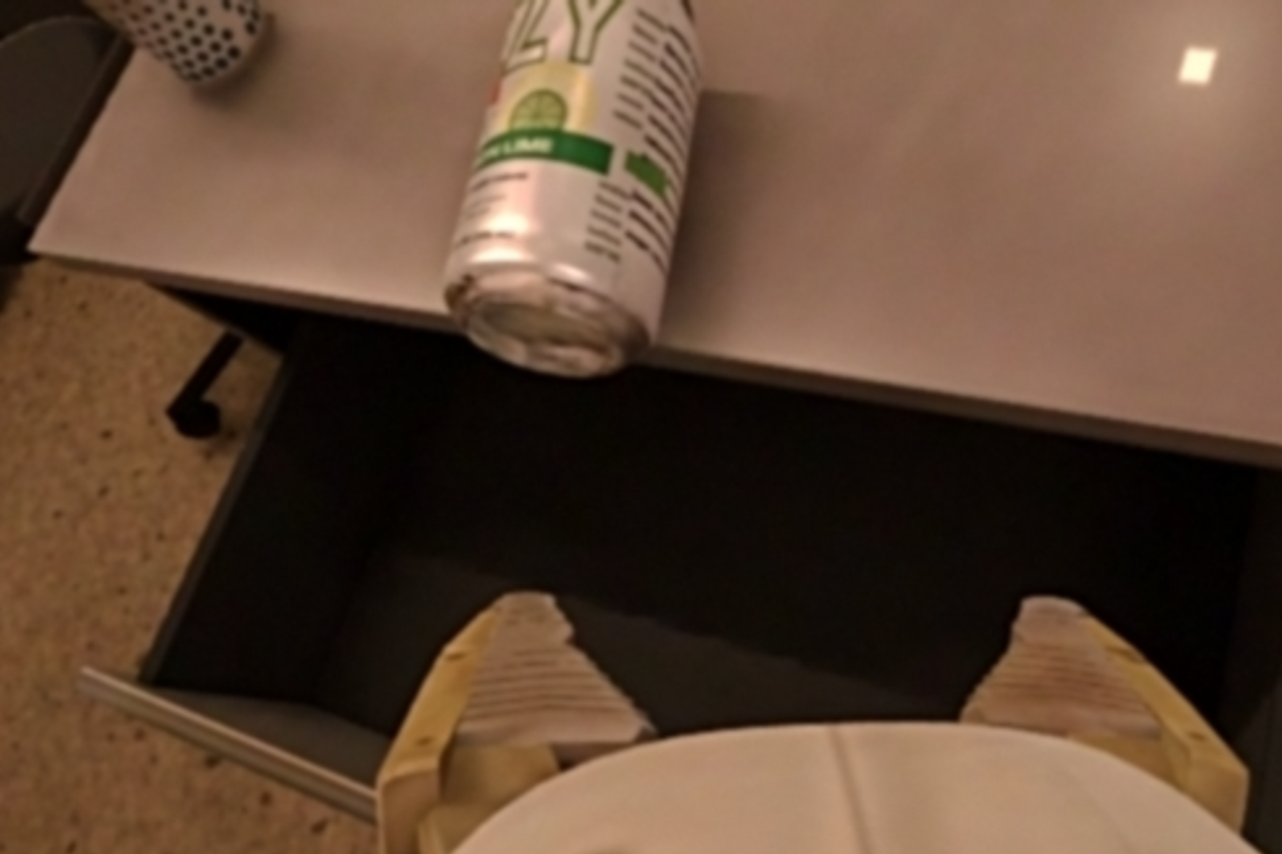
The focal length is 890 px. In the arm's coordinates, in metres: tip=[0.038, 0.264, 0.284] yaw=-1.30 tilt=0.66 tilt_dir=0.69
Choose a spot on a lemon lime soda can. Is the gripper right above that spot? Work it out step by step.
Lemon lime soda can: pixel (570, 111)
Where the gripper would land: (927, 719)
Offset right in the image ≈ -0.055 m
Offset up in the image ≈ 0.148 m
Image right, in the arm's axes = (cos(yaw), sin(yaw)) = (cos(-1.30), sin(-1.30)) = (0.267, -0.964)
Image up, in the arm's axes = (-sin(yaw), cos(yaw)) = (0.964, 0.267)
Move = offset right × image right + offset up × image up = -0.055 × (0.267, -0.964) + 0.148 × (0.964, 0.267) = (0.128, 0.093) m
New position = tip + move = (0.038, 0.264) + (0.128, 0.093) = (0.166, 0.357) m
Length of the move = √(0.128² + 0.093²) = 0.158 m
Lined up (within 0.02 m)? 0.158 ≥ 0.02, so no
